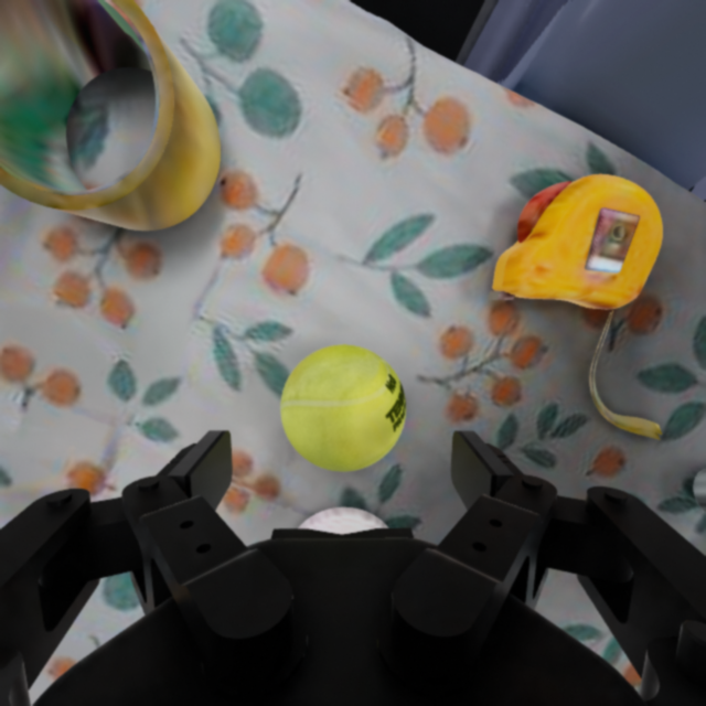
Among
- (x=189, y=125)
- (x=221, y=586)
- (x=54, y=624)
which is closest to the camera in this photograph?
(x=221, y=586)

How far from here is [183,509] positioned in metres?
0.08

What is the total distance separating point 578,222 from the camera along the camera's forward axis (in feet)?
0.61

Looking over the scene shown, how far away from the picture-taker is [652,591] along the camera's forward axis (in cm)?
7.1

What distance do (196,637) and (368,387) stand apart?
125 millimetres

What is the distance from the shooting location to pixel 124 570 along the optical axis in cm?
9.2

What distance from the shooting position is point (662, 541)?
0.253 ft

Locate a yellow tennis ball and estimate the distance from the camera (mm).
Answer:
[342,424], 167 mm

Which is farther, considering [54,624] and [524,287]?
[524,287]

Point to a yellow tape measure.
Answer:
(568, 227)

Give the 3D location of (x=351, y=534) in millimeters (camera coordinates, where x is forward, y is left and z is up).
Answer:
(81, 0, -40)

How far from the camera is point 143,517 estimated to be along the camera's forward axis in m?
0.07

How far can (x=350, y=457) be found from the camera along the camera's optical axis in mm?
173

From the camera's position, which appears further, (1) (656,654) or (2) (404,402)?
(2) (404,402)

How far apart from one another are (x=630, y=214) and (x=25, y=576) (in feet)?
0.84

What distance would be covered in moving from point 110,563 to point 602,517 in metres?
0.12

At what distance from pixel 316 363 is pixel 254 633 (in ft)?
0.45

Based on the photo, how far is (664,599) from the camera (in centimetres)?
6.7

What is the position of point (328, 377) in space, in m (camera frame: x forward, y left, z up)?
(0.172, 0.012, -0.012)
